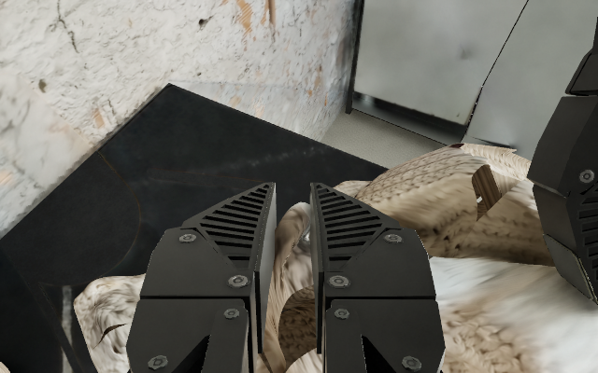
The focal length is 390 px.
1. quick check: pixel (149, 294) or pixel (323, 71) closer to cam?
The nearer one is pixel (149, 294).
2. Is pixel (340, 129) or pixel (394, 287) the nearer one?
Pretty sure it's pixel (394, 287).
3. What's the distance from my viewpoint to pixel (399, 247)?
That's 10.4 centimetres.
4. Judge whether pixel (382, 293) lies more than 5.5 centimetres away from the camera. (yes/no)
yes
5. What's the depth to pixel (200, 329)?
Its depth is about 7.3 centimetres.
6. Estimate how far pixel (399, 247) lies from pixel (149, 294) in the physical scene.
About 6.3 centimetres apart.
